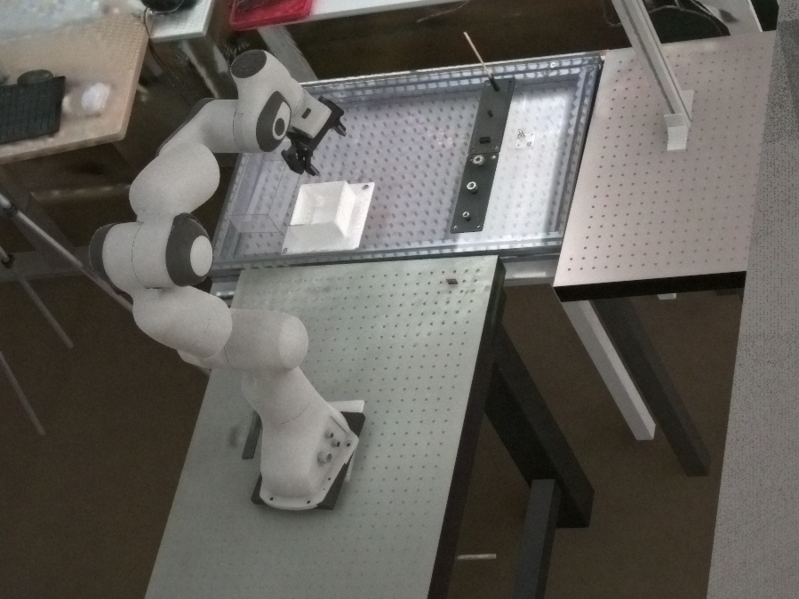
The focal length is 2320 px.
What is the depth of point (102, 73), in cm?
537.3
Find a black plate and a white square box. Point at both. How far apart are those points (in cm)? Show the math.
Black plate: pixel (499, 99), depth ≈ 482.1 cm
White square box: pixel (335, 204), depth ≈ 480.5 cm
Gap in the image plane ≈ 40.4 cm
Depth gap = 482.1 − 480.5 = 1.6 cm
Straight-line distance = √(gap in the image plane² + depth gap²) = √(40.4² + 1.6²) = 40.4 cm
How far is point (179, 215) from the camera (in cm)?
384.9
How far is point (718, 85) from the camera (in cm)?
463.2
